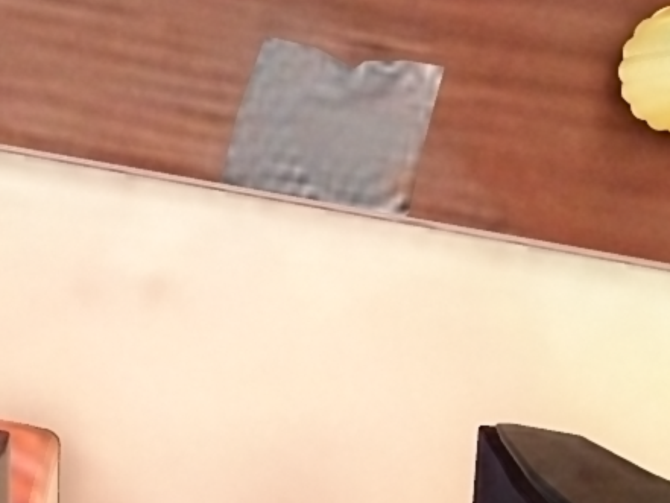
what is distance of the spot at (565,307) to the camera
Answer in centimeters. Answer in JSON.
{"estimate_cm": 15.1}
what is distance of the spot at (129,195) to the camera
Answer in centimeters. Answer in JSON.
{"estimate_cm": 14.4}
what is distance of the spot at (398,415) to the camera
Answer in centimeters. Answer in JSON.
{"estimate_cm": 15.0}
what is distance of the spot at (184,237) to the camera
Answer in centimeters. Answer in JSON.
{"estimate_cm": 14.5}
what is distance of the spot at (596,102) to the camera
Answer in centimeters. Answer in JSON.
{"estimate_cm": 25.0}
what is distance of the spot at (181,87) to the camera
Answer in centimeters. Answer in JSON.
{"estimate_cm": 23.9}
